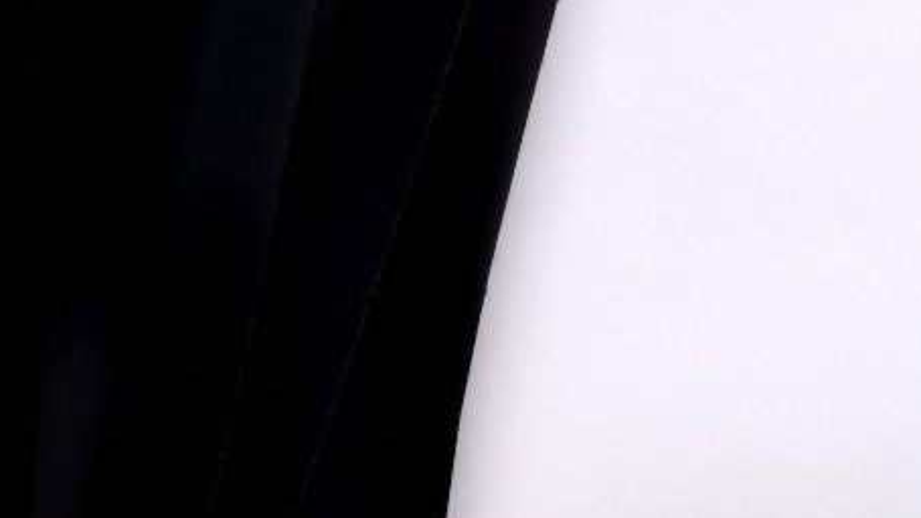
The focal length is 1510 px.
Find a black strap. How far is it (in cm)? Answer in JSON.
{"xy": [201, 152], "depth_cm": 21.1}
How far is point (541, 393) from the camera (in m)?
0.230
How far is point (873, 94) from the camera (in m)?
0.228
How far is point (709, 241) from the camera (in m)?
0.229
